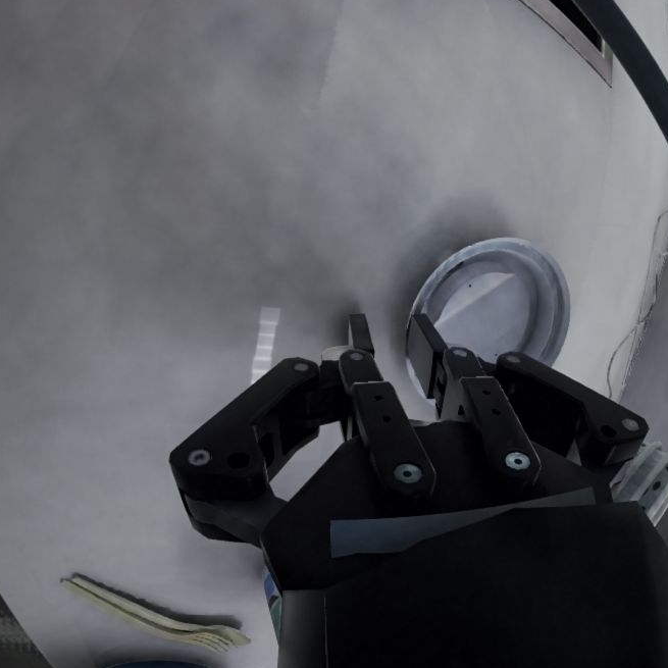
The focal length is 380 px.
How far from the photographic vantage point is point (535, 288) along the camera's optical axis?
7.29 inches

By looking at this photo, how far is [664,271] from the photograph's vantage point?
12.20 inches

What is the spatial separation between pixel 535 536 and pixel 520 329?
0.174m

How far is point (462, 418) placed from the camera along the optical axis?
0.100 metres

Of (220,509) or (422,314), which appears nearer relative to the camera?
(220,509)

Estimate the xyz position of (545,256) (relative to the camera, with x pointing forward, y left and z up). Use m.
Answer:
(0.161, -0.101, 0.036)

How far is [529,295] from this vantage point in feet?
0.612

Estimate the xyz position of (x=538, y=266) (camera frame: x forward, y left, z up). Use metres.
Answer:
(0.167, -0.101, 0.032)

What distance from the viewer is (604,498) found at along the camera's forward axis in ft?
0.224

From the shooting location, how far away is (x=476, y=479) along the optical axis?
0.078 m

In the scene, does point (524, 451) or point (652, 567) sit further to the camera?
point (524, 451)

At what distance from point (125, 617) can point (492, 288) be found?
0.974ft

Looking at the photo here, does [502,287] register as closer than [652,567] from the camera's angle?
No

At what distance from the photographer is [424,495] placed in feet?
0.228

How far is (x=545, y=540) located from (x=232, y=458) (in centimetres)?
6.8

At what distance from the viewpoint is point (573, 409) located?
0.329 feet

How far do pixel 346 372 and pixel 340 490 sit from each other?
1.75 inches

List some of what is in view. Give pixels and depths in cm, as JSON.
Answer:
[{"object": "cream utensils", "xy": [238, 640], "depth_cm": 22.7}, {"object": "cream fork", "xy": [151, 628], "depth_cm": 18.3}]
